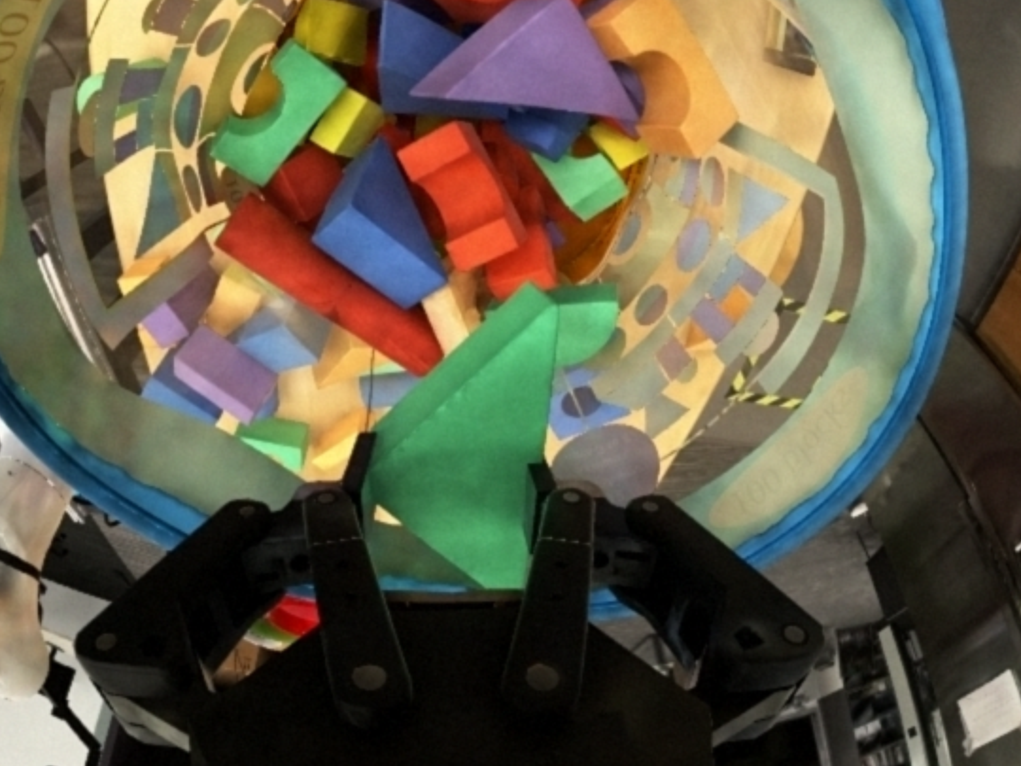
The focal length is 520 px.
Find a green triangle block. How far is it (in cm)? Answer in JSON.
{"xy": [464, 432], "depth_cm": 13.5}
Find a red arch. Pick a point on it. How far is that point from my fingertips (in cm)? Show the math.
Where the fingertips would meet: at (446, 456), depth ≈ 16.6 cm
Red arch: at (477, 193), depth ≈ 27.1 cm
Forward = object depth - fingertip depth = 27.1 - 16.6 = 10.5 cm
Right of the fingertips ≈ 1.9 cm
Down from the fingertips ≈ -12.9 cm
Distance = sqrt(forward^2 + right^2 + down^2) = sqrt(10.5^2 + 1.9^2 + (-12.9)^2) = 16.7 cm
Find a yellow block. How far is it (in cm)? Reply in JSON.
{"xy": [341, 23], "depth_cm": 22.9}
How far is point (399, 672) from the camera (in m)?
0.07
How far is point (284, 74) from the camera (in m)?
0.22
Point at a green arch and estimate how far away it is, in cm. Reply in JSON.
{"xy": [307, 93], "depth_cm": 23.2}
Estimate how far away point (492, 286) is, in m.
0.29
